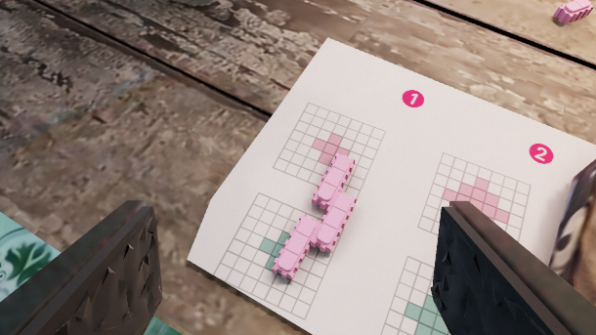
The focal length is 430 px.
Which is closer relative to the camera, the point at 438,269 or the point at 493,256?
the point at 493,256

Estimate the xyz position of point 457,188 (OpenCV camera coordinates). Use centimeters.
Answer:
(6.0, 0.8, 16.3)

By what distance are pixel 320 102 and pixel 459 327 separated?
12.0 centimetres

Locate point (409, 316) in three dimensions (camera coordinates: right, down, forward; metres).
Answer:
(0.036, 0.049, 0.141)

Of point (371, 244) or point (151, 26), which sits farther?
point (151, 26)

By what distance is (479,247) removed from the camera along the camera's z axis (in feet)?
0.231

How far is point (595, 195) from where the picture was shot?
14.0 cm

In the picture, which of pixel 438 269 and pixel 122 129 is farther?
pixel 122 129

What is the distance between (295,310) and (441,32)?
14.4 cm

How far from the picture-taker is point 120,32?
20.3 cm

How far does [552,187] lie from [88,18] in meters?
0.217

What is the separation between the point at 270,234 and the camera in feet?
0.504

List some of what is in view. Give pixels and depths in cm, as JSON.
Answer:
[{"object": "loose pink block", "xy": [584, 10], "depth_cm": 20.4}]

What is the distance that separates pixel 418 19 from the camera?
208 mm

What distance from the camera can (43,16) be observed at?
208mm

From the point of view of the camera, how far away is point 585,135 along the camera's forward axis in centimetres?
17.7

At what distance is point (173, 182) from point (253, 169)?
0.102 feet

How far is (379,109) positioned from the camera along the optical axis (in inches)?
7.08
